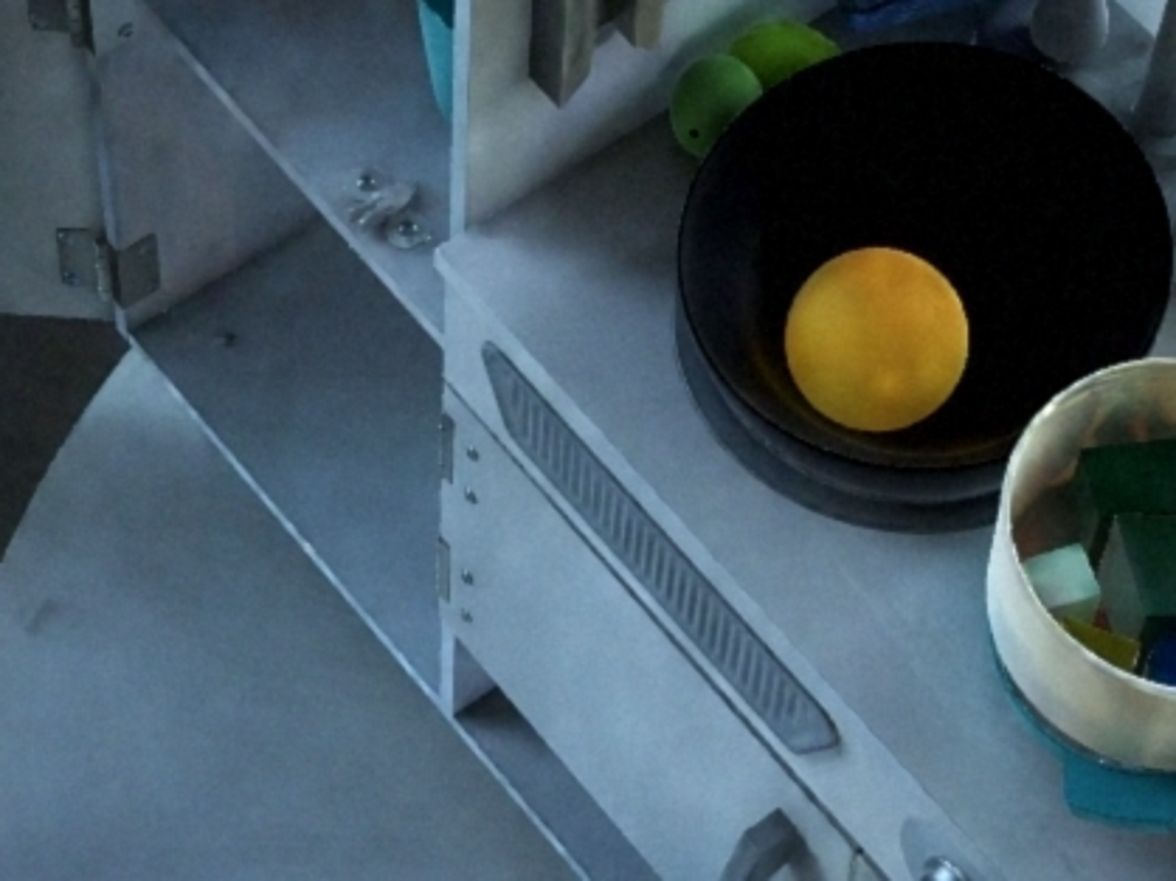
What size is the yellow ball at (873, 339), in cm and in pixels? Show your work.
True size ~ 6.2 cm
Edge pixels: (785, 339), (967, 339)
Size in pixels = 967 - 785 = 182 px
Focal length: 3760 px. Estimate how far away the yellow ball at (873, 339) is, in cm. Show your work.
Depth = focal length * true size / size in pixels = 3760 * 6.2 / 182 = 128.1 cm
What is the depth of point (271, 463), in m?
1.690
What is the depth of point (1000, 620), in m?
1.199
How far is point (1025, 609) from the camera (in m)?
1.169
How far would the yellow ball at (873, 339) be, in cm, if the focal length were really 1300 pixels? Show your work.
Depth = focal length * true size / size in pixels = 1300 * 6.2 / 182 = 44.3 cm
